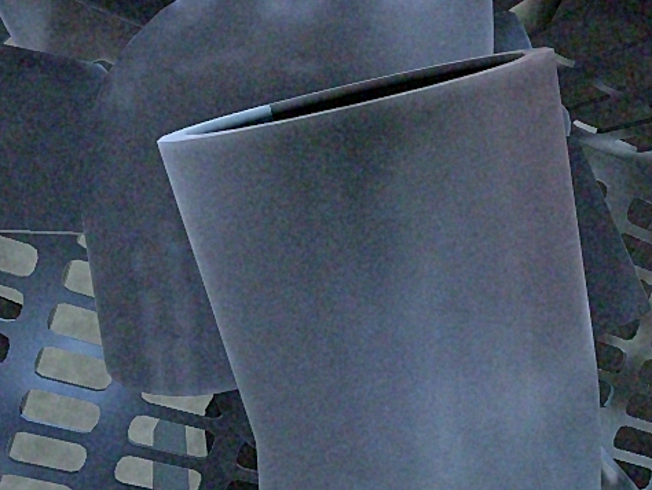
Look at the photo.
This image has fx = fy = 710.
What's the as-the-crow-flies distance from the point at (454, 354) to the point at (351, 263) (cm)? 1.3 cm
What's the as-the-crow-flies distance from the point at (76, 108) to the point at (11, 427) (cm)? 12.5 cm
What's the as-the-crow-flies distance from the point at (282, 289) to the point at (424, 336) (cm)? 1.4 cm
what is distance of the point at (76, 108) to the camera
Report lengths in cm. 17.8 cm
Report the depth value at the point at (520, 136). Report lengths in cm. 6.5 cm
